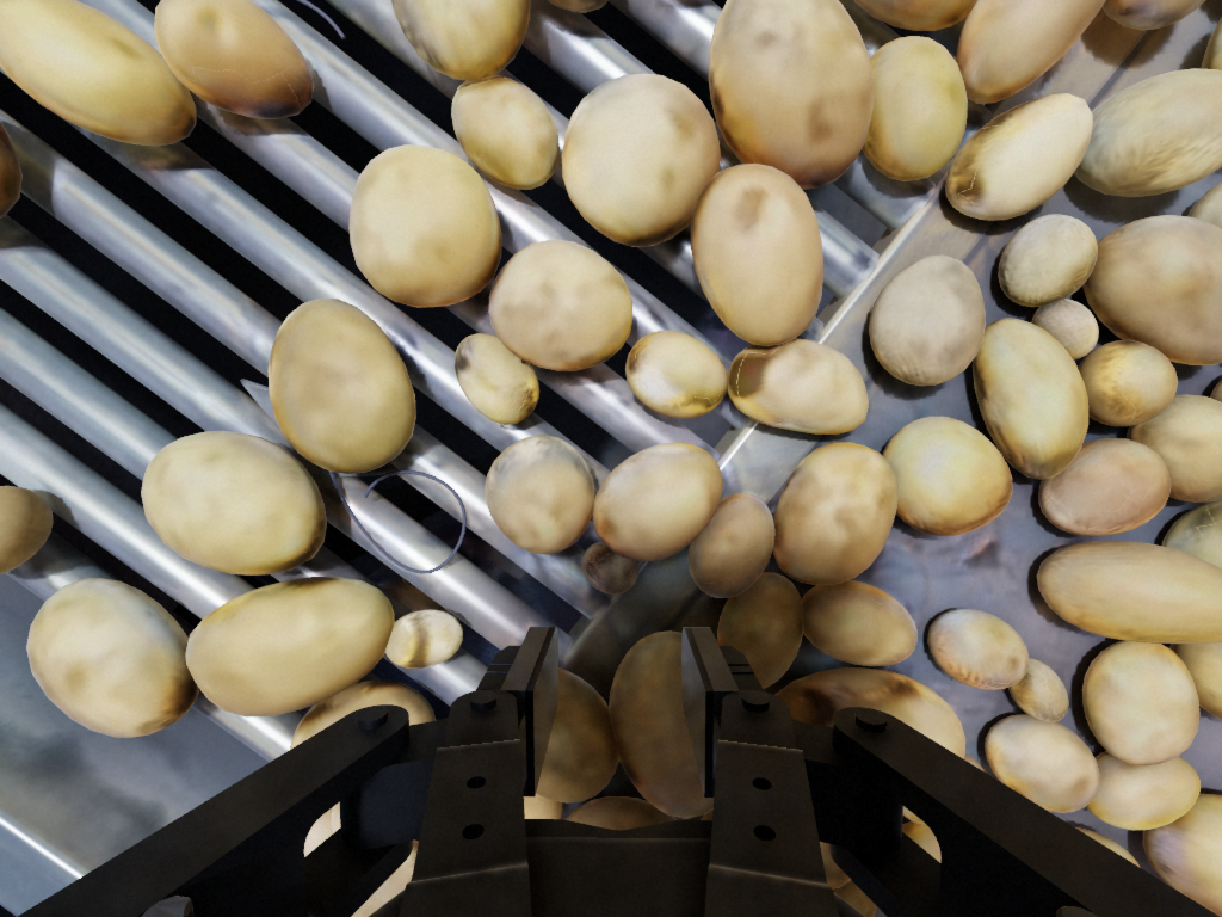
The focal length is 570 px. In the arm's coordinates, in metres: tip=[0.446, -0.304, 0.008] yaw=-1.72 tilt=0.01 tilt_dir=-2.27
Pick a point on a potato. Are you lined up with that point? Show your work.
Potato: pixel (587, 315)
Going straight down, the gripper lands at: (619, 593)
Gap right in the picture ≈ -0.010 m
Gap up in the picture ≈ 0.095 m
Picture right, in the arm's axes = (cos(yaw), sin(yaw)) = (cos(-1.72), sin(-1.72)) = (-0.149, -0.989)
Picture up, in the arm's axes = (-sin(yaw), cos(yaw)) = (0.989, -0.149)
Move = gap right × picture right + gap up × picture up = -0.010 × (-0.149, -0.989) + 0.095 × (0.989, -0.149) = (0.095, -0.004) m
New position = tip + move = (0.446, -0.304) + (0.095, -0.004) = (0.541, -0.308) m
Length of the move = √(0.095² + (-0.004)²) = 0.095 m
Lined up (within 0.02 m)? 0.095 ≥ 0.02, so no
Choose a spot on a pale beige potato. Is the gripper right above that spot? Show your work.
Pale beige potato: pixel (1038, 763)
Going straight down, the gripper lands at: (619, 593)
Gap right in the picture ≈ 0.146 m
Gap up in the picture ≈ -0.057 m
Picture right, in the arm's axes = (cos(yaw), sin(yaw)) = (cos(-1.72), sin(-1.72)) = (-0.149, -0.989)
Picture up, in the arm's axes = (-sin(yaw), cos(yaw)) = (0.989, -0.149)
Move = gap right × picture right + gap up × picture up = 0.146 × (-0.149, -0.989) + (-0.057) × (0.989, -0.149) = (-0.078, -0.136) m
New position = tip + move = (0.446, -0.304) + (-0.078, -0.136) = (0.368, -0.440) m
Length of the move = √((-0.078)² + (-0.136)²) = 0.157 m
Lined up (within 0.02 m)? 0.157 ≥ 0.02, so no
